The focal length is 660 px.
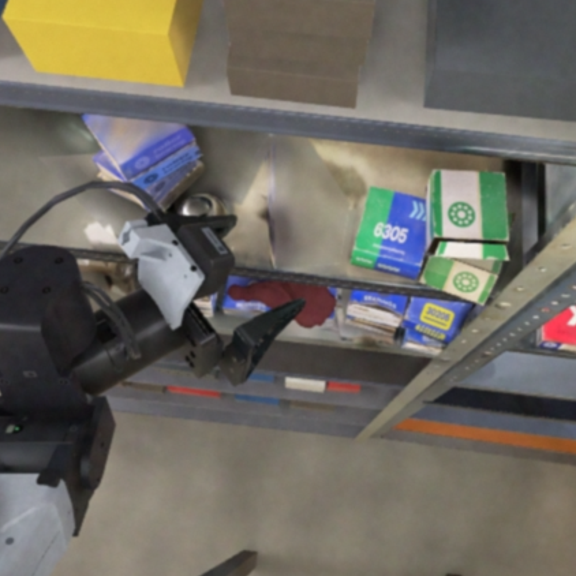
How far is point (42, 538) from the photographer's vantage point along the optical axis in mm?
391

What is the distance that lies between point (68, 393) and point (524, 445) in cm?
152.4

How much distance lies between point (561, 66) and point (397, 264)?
0.926 feet

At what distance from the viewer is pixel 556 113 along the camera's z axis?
1.237ft

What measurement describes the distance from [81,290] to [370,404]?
3.354 feet

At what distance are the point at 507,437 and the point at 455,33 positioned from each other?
1551 mm

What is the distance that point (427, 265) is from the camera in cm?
61.3

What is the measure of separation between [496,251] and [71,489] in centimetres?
37.1

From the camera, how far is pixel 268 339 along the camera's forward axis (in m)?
0.553

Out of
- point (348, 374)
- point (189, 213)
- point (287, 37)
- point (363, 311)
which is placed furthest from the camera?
point (348, 374)

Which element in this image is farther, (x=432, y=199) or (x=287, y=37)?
(x=432, y=199)

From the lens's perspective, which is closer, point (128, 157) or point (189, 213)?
point (128, 157)

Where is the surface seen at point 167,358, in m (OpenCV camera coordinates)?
(-0.206, 0.119, 1.165)

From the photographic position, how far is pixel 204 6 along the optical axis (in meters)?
0.419

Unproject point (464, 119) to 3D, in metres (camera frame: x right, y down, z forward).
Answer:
(0.107, -0.102, 0.388)

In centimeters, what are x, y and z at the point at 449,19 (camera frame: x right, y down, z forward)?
(9.2, -15.3, 36.1)

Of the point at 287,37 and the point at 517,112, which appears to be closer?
the point at 287,37

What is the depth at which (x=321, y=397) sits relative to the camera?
139.4cm

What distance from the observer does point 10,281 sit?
429 mm

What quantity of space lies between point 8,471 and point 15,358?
66mm

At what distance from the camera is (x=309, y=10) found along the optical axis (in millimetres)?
322

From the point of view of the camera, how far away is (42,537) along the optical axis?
391mm

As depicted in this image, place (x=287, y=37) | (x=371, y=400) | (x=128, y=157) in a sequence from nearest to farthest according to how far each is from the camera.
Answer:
1. (x=287, y=37)
2. (x=128, y=157)
3. (x=371, y=400)
